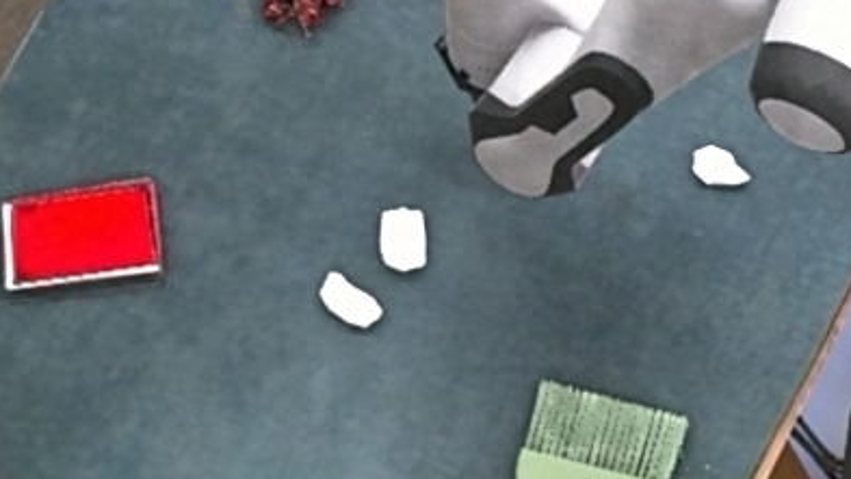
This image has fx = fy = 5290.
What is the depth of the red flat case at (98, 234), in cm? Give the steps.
Real size ≈ 12.8 cm
Endpoints: (2, 246), (157, 227)
Size in pixels = √((157 - 2)² + (246 - 227)²) = 156 px
Distance = focal length · real size / size in pixels = 5290 · 12.8 / 156 = 434.1 cm
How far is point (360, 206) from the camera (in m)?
4.367
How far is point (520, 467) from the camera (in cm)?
425.4
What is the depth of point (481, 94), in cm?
419.5
